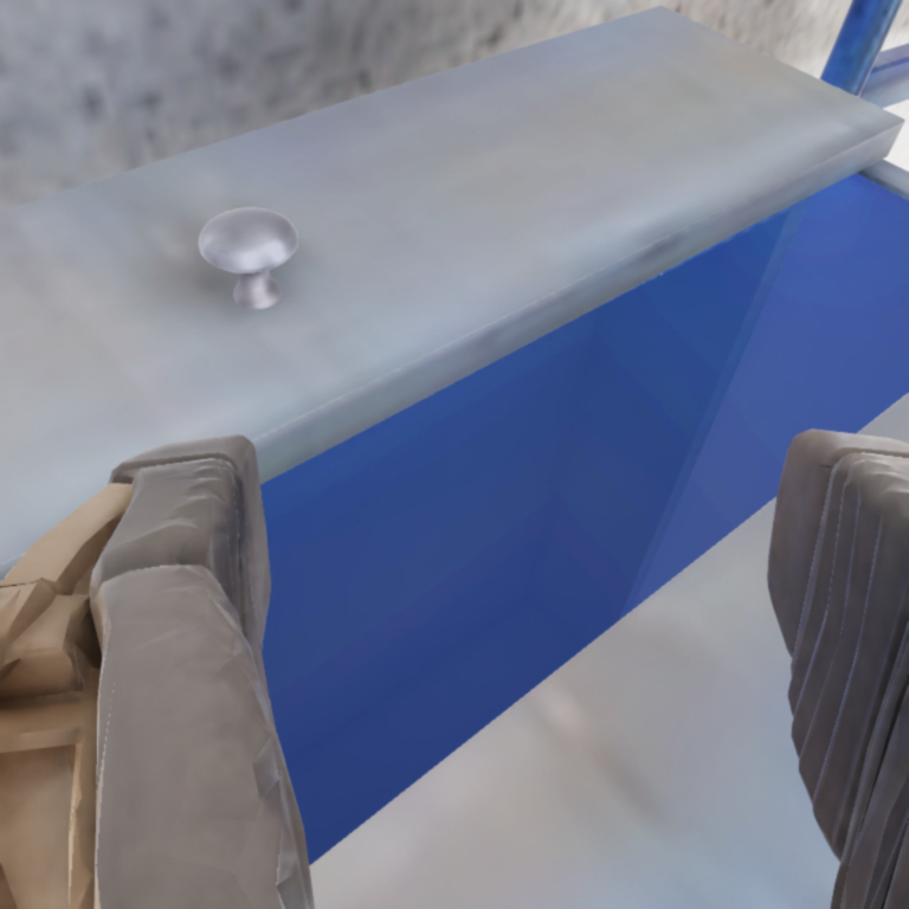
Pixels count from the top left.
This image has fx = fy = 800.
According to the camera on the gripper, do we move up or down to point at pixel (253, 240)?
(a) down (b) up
(b)
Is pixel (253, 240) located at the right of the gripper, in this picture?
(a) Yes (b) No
(b)
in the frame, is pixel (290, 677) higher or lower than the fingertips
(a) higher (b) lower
(b)
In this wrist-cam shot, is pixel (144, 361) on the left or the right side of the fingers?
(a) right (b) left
(b)
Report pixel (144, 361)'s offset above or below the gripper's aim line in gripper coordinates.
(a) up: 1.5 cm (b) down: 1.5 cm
(b)
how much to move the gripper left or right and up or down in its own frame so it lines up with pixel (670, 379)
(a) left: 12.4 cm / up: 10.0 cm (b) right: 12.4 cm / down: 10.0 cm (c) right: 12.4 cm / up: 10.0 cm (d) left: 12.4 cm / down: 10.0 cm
(b)
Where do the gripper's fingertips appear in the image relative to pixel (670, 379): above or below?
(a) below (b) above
(a)
